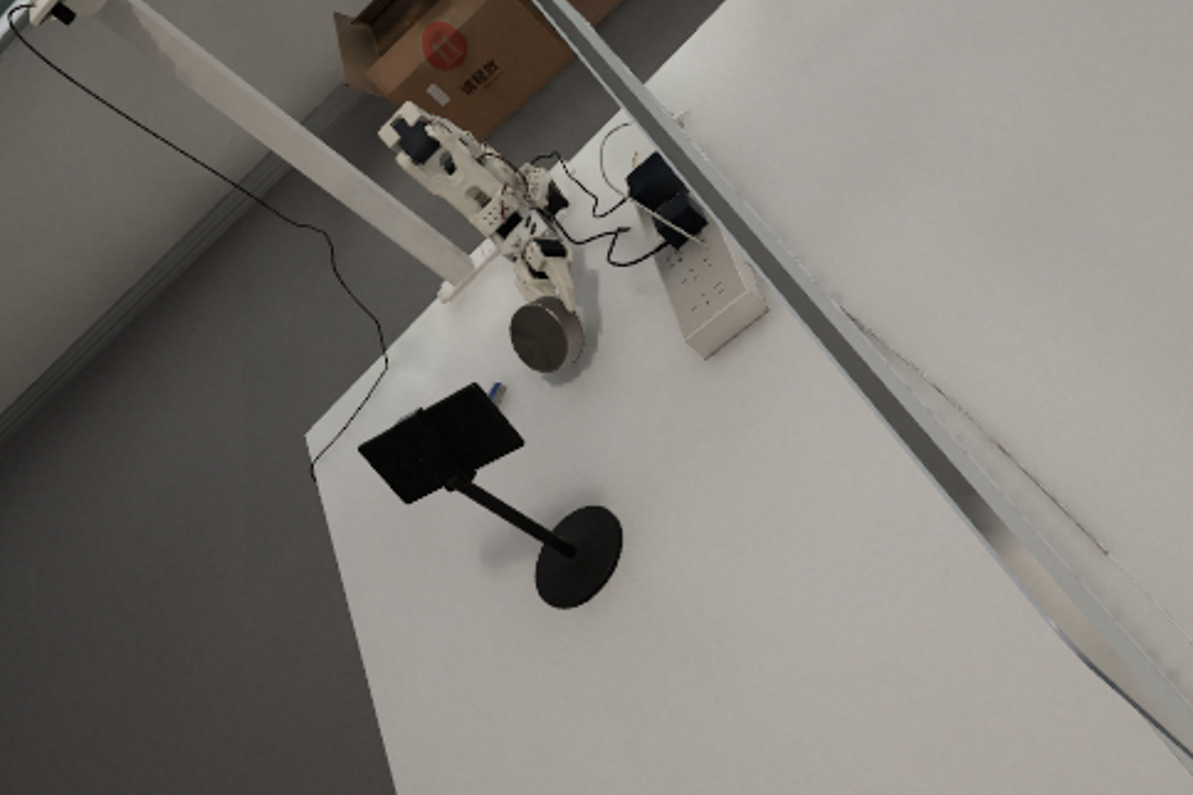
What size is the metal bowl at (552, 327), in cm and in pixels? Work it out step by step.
Real span ≈ 8.1 cm
Edge pixels: (515, 350), (580, 318)
Apparent span = √((580 − 515)² + (350 − 318)²) = 72 px
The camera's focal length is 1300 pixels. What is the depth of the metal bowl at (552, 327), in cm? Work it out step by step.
Depth = focal length × real span ÷ apparent span = 1300 × 8.1 ÷ 72 = 146.2 cm
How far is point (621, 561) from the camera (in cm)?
124.5
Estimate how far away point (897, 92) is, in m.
1.31
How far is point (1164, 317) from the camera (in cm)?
99.8
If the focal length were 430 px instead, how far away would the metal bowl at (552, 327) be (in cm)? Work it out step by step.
Depth = focal length × real span ÷ apparent span = 430 × 8.1 ÷ 72 = 48.4 cm
